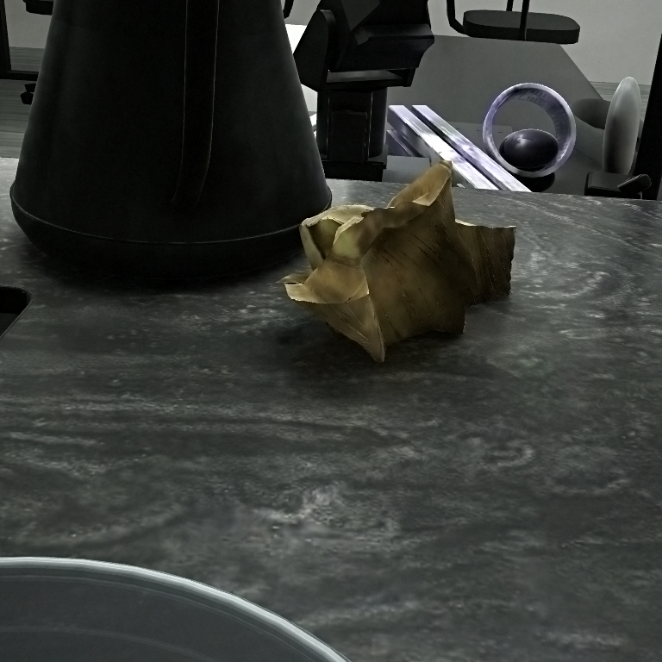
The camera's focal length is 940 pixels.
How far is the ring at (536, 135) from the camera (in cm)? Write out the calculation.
Real size ≈ 8.7 cm
Edge pixels: (494, 101), (566, 160)
Size in pixels = √((566 − 494)² + (160 − 101)²) = 93 px
Depth = focal length × real size / size in pixels = 940 × 8.7 / 93 = 87.9 cm
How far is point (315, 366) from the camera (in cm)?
34.5
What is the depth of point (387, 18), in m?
0.681
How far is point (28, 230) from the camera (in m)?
0.416
